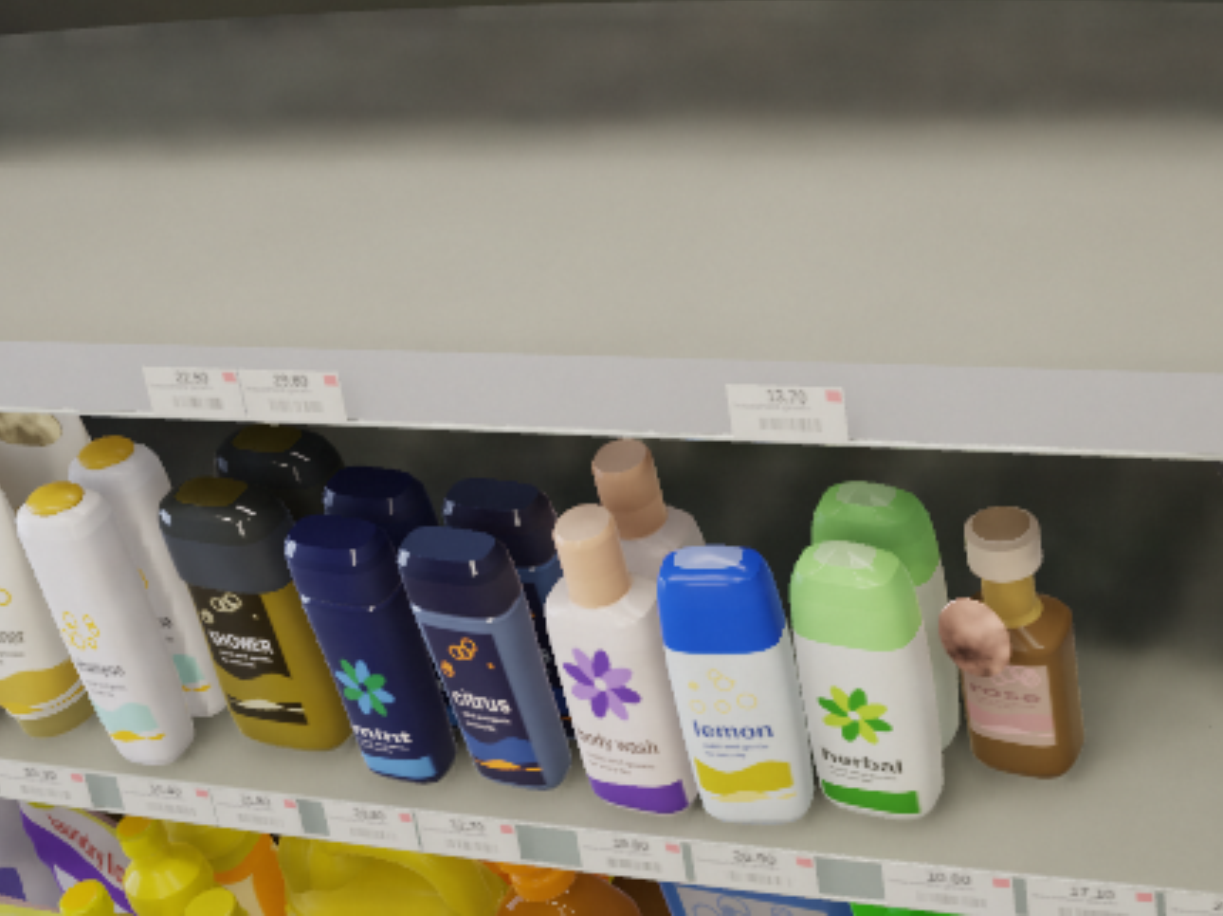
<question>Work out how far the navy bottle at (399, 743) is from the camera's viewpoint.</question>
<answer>104.9cm</answer>
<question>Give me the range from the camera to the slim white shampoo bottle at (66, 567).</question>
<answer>105.1cm</answer>
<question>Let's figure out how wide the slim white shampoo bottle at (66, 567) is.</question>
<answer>5.0cm</answer>
